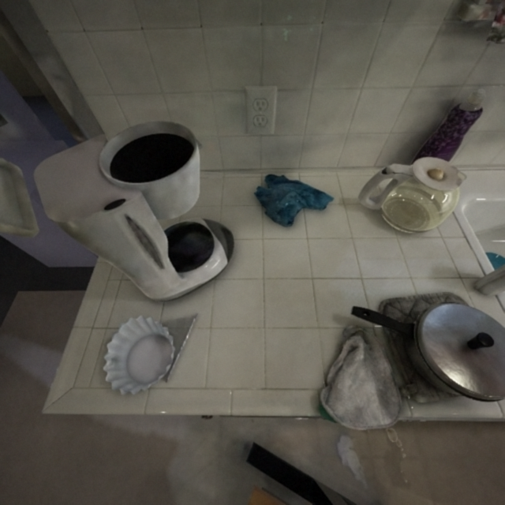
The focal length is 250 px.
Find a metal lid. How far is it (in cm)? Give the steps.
Pixel: (465, 336)
Edge pixels: (461, 303), (461, 391)
Size in the image = 391 - 303 = 88 px
True size ≈ 15.2 cm
Depth = focal length · true size / size in the image = 250 · 15.2 / 88 = 43.2 cm
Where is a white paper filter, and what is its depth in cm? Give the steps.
Pixel: (144, 353)
Edge pixels: (149, 317), (152, 383)
Size in the image = √((152 - 149)² + (383 - 317)²) = 66 px
True size ≈ 12.5 cm
Depth = focal length · true size / size in the image = 250 · 12.5 / 66 = 47.3 cm
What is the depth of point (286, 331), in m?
0.524
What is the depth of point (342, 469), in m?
1.111
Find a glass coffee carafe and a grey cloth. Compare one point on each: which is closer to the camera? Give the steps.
Glass coffee carafe: at (417, 193), depth ≈ 55.1 cm
Grey cloth: at (371, 382), depth ≈ 46.3 cm
Compare the depths: 46.3 < 55.1
Closer to the camera: grey cloth
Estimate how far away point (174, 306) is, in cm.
55.7
